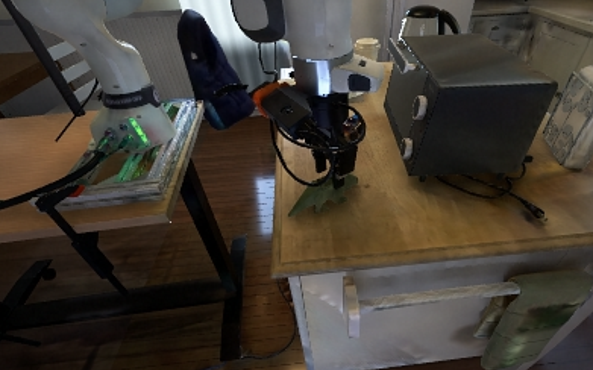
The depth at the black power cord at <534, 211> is 49.7 centimetres.
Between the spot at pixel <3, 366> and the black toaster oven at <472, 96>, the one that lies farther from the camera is the spot at pixel <3, 366>.
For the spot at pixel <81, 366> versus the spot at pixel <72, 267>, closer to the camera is the spot at pixel <81, 366>.
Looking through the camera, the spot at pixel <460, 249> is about 48.0 centimetres away.
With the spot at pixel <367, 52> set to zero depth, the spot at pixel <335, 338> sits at -38.4 centimetres.
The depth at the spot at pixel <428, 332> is 69.0 centimetres.
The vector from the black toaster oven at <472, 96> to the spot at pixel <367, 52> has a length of 64.2 centimetres.
